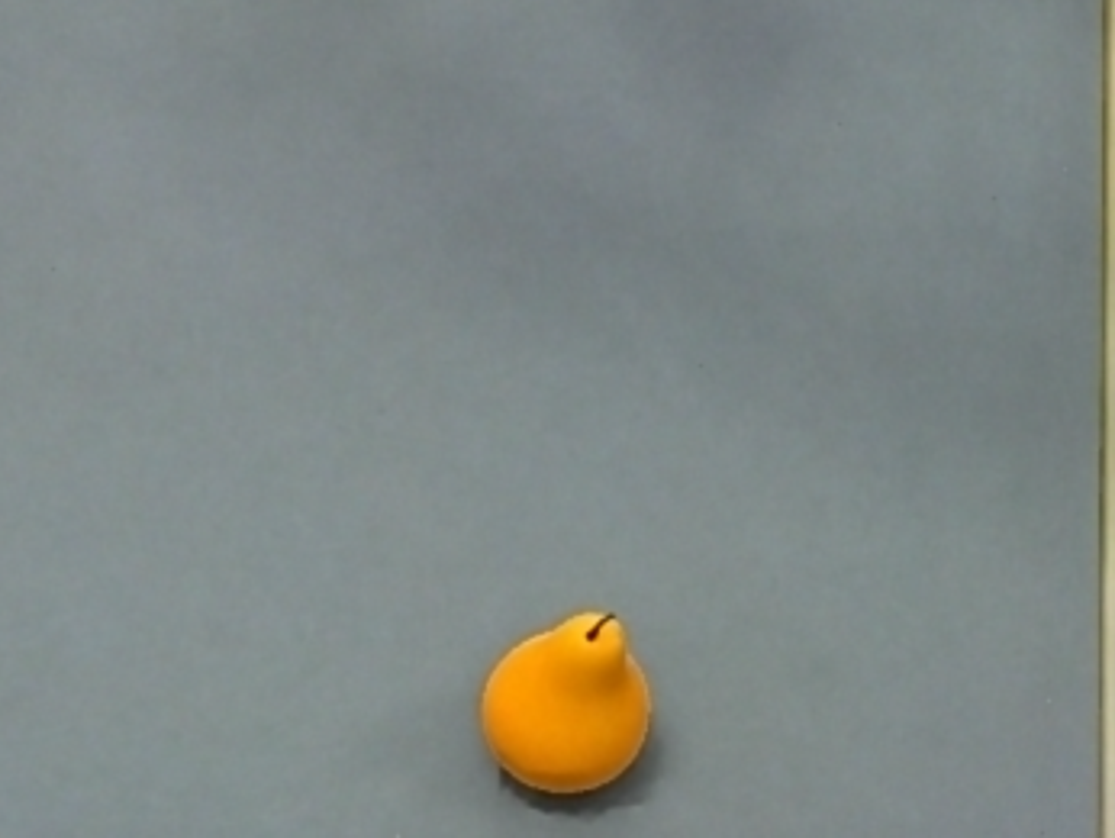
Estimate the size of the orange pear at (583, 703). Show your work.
Actual span ~ 7.5 cm
Endpoints: (493, 749), (640, 675)
Span in the image = sqrt((640 - 493)**2 + (749 - 675)**2) = 165 px
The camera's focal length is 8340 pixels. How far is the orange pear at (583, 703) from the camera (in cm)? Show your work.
Distance from the camera = focal length * actual span / span in the image = 8340 * 7.5 / 165 = 379.1 cm
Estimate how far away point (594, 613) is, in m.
3.87
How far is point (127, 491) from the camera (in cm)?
391.3
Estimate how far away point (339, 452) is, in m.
3.93
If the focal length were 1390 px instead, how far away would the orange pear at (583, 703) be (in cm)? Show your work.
Distance from the camera = focal length * actual span / span in the image = 1390 * 7.5 / 165 = 63.2 cm
